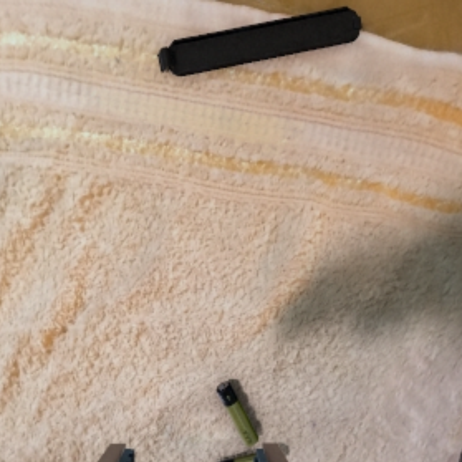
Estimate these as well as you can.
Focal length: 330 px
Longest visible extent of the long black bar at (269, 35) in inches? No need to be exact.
Roughly 5in.
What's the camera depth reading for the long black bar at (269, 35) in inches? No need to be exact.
7in.
